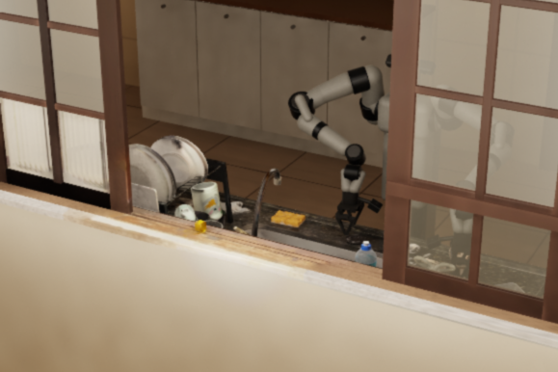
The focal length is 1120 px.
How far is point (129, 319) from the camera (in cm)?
358.6
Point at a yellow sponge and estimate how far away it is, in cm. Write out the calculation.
Position in the image: (281, 218)
Edges: (273, 215), (302, 221)
Apparent size = √((302 - 273)² + (221 - 215)²) = 30 px
Actual size ≈ 11.0 cm
Distance = focal length · actual size / apparent size = 1120 · 11.0 / 30 = 410.7 cm
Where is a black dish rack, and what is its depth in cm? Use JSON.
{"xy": [216, 170], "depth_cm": 391.7}
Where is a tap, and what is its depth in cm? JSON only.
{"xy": [277, 171], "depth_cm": 347.3}
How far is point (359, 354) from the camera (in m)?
3.206
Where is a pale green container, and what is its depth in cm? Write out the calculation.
Position in the image: (200, 198)
Edges: (193, 204), (219, 199)
Apparent size = √((219 - 193)² + (204 - 199)²) = 26 px
Actual size ≈ 8.8 cm
Distance = focal length · actual size / apparent size = 1120 · 8.8 / 26 = 379.1 cm
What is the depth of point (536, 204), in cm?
287.5
